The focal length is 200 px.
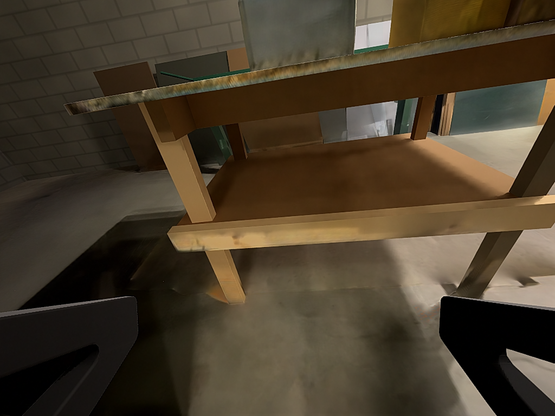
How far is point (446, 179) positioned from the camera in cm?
73.3

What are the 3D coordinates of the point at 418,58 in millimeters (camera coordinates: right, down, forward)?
(327, -347, 476)

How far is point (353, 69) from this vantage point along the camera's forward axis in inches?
19.47

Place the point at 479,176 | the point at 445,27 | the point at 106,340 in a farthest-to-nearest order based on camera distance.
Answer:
the point at 479,176 > the point at 445,27 > the point at 106,340

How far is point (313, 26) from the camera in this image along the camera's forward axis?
312 mm

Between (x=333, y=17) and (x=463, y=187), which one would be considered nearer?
(x=333, y=17)

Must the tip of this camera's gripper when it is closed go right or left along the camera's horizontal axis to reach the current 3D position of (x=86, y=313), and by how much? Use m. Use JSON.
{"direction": "left", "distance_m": 0.050}

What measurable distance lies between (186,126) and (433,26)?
1.714ft

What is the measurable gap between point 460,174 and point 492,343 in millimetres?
941

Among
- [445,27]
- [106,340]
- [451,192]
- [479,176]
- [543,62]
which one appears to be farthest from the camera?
[479,176]

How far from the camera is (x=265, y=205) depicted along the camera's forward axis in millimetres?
754

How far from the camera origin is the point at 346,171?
0.901 meters

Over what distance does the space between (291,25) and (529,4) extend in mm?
302

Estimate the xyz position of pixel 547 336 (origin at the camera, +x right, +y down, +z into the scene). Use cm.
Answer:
(5.4, 2.6, 4.1)

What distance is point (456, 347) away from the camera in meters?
0.061

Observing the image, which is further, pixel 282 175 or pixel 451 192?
pixel 282 175

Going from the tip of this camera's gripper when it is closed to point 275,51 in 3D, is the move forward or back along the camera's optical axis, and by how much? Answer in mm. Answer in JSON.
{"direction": "forward", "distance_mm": 275}

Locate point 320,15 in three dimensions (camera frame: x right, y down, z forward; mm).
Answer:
(64, -286, 304)

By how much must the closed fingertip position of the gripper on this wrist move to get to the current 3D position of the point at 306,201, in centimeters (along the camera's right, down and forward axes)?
(10.1, -6.0, 67.2)

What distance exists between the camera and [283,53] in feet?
1.118

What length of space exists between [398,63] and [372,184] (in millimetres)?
392

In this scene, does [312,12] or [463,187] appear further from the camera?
[463,187]

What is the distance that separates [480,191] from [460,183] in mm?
64

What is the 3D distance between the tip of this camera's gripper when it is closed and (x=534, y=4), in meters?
0.471

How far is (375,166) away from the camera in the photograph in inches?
35.61

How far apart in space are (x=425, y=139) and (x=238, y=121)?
104.5 centimetres

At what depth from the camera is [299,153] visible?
1187 mm
